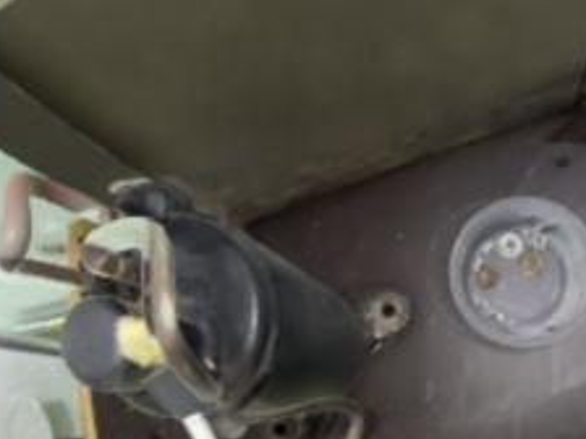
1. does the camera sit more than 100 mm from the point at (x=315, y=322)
yes
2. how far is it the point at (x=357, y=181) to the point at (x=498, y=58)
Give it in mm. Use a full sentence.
A straight line from the point at (x=357, y=181) to the point at (x=498, y=58) would be 169 mm long.
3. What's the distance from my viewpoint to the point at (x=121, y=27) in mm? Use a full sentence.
The camera sees the point at (x=121, y=27) at a depth of 210 mm.
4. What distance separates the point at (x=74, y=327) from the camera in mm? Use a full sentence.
Measured from the camera, the point at (x=74, y=327) is 177 mm away.
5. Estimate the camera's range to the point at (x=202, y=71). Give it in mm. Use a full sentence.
The point at (x=202, y=71) appears at a camera distance of 252 mm.
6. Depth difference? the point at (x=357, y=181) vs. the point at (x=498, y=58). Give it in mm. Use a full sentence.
Along the optical axis, the point at (x=357, y=181) is offset behind the point at (x=498, y=58) by 132 mm.
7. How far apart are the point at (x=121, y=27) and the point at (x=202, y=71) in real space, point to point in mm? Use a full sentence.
The straight-line distance between the point at (x=121, y=27) and the point at (x=202, y=71) is 54 mm.
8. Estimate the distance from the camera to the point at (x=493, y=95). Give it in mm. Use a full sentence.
The distance from the camera to the point at (x=493, y=95) is 336 mm.
